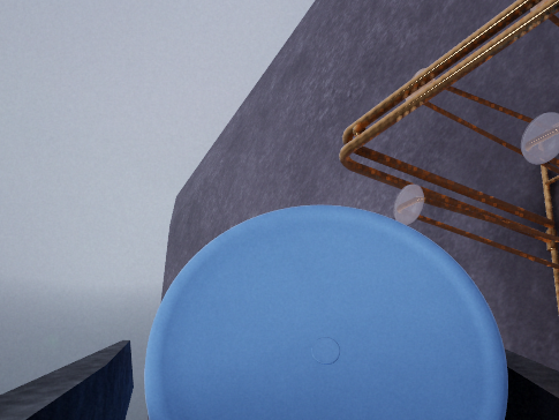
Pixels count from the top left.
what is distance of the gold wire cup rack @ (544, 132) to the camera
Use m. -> Roughly 0.235 metres.
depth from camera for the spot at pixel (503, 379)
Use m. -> Close to 0.090 metres.
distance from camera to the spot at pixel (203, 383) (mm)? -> Maybe 91 millimetres.
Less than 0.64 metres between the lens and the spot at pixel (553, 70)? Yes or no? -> yes
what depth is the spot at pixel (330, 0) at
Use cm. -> Looks like 84.7 centimetres.
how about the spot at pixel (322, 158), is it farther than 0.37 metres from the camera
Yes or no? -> yes
